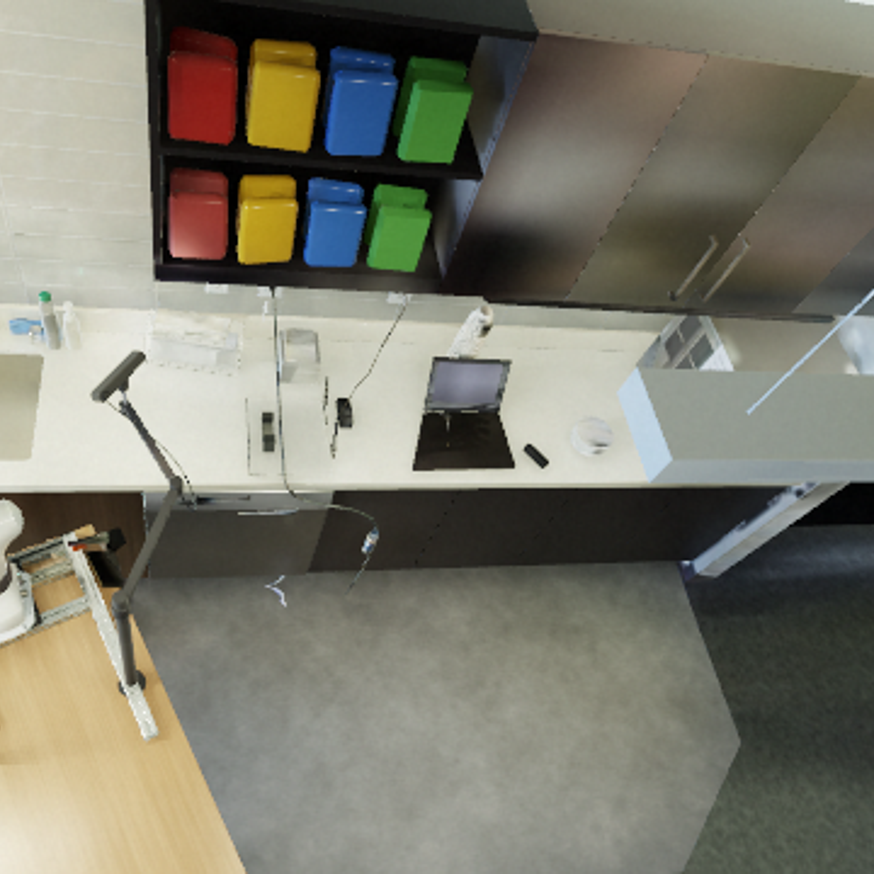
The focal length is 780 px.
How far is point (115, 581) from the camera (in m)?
2.283
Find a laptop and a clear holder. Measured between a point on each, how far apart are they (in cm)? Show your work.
Laptop: at (474, 394), depth ≈ 269.5 cm
Clear holder: at (188, 331), depth ≈ 250.5 cm
Offset in the image plane ≈ 96.0 cm
Depth offset = 269.5 - 250.5 = 19.0 cm
Distance = √(offset in the image plane² + depth offset²) = √(96.0² + 19.0²) = 97.9 cm
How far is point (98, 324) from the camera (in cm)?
259.7
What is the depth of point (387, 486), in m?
2.548
